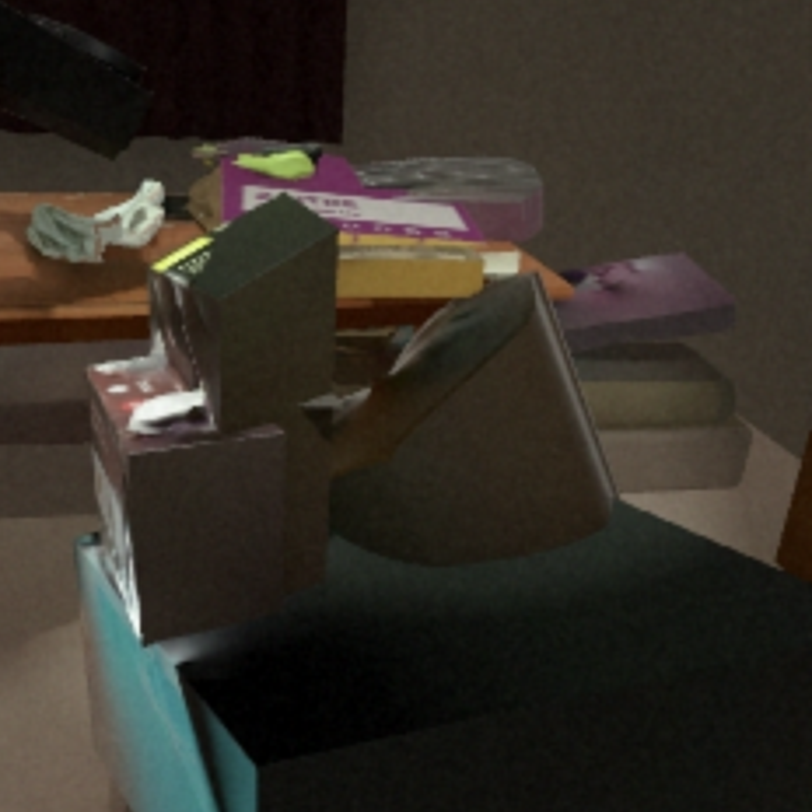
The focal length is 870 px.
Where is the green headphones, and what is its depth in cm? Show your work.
Pixel: (295, 159)
Endpoints: (193, 150), (317, 162)
Span in the image = √((317 − 193)² + (162 − 150)²) = 125 px
Actual span ≈ 19.1 cm
Distance from the camera = focal length × actual span ÷ span in the image = 870 × 19.1 ÷ 125 = 132.9 cm
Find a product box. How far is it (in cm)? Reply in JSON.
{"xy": [162, 481], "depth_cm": 81.2}
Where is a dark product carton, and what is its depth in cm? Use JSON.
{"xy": [260, 285], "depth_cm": 79.6}
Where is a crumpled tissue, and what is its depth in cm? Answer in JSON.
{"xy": [47, 225], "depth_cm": 122.3}
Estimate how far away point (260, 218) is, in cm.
94.1
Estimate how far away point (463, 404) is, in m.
1.000
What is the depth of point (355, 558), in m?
1.038
